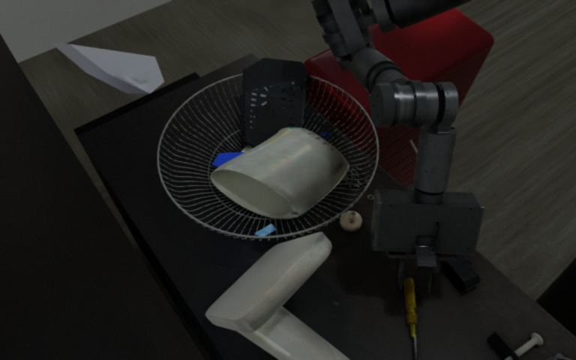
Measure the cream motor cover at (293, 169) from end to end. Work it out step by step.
True size ≈ 21.1 cm
Endpoints: (238, 203), (333, 146)
Size in pixels = √((333 - 238)² + (203 - 146)²) = 111 px
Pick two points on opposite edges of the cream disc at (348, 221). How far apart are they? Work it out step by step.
True size ≈ 4.1 cm
Endpoints: (339, 221), (362, 221)
Size in pixels = 362 - 339 = 23 px
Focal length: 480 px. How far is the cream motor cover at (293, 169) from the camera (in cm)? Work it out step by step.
Distance from the camera = focal length × true size / size in pixels = 480 × 21.1 / 111 = 91.2 cm
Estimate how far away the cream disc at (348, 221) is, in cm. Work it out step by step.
Distance from the camera = focal length × true size / size in pixels = 480 × 4.1 / 23 = 85.6 cm
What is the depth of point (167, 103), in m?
1.12
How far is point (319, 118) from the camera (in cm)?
107.3
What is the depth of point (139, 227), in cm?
91.1
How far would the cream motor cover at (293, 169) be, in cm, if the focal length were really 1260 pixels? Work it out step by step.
Distance from the camera = focal length × true size / size in pixels = 1260 × 21.1 / 111 = 239.5 cm
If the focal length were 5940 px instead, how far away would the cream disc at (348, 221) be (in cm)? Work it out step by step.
Distance from the camera = focal length × true size / size in pixels = 5940 × 4.1 / 23 = 1058.9 cm
